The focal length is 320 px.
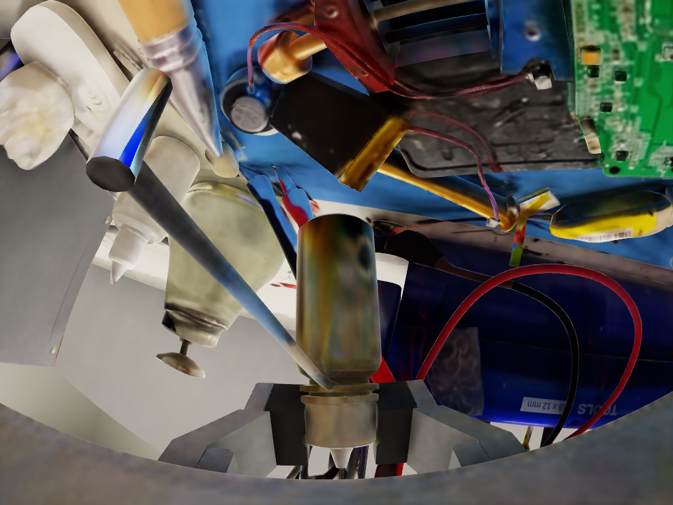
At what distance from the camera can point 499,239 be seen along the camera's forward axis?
0.159m

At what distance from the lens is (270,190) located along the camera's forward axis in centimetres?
15.6

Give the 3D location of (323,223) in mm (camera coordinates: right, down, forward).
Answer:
(-3, -7, 83)

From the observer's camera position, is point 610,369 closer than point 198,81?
No

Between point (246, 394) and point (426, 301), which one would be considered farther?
point (246, 394)

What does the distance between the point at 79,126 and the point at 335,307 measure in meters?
0.182

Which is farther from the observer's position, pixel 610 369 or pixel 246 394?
pixel 246 394

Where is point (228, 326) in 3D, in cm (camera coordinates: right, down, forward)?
(-6.7, 4.6, 18.9)

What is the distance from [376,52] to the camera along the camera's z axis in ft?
0.218

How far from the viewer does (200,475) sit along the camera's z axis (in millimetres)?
35

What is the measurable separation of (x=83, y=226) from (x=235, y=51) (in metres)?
0.216

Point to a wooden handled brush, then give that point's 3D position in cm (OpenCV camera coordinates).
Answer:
(188, 57), at (-4.5, -5.9, 7.8)

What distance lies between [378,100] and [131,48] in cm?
10.8

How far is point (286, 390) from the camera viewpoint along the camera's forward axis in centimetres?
7.8

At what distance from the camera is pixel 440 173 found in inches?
4.09

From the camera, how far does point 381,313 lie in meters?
0.158

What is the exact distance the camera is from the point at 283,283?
0.358 metres
